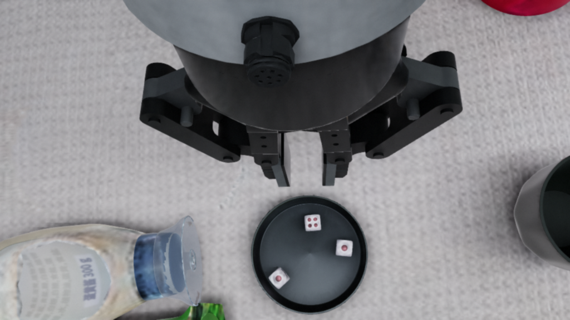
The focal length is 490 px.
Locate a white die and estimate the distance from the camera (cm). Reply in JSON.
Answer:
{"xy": [276, 276], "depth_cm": 34.1}

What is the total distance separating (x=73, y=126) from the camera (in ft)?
1.291

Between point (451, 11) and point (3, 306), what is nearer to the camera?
point (3, 306)

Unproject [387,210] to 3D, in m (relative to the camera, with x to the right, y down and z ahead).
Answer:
(0.076, 0.038, 0.362)

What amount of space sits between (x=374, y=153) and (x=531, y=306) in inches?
7.96

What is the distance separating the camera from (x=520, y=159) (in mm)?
361

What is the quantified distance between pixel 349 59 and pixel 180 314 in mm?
292

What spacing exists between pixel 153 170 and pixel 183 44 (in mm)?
288

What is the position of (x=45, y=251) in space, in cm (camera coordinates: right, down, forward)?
(-16.0, 6.1, 32.5)

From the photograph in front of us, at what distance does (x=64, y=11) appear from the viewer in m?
0.413

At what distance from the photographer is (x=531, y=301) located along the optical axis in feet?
1.123

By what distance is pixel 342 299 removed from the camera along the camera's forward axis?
0.341 meters

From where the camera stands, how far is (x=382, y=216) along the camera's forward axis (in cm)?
36.1

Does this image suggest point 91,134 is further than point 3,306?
Yes

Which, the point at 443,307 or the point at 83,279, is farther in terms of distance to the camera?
the point at 443,307

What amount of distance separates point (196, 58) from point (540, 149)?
12.45 inches

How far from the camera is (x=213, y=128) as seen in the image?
384 mm

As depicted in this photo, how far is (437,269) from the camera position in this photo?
0.351 m
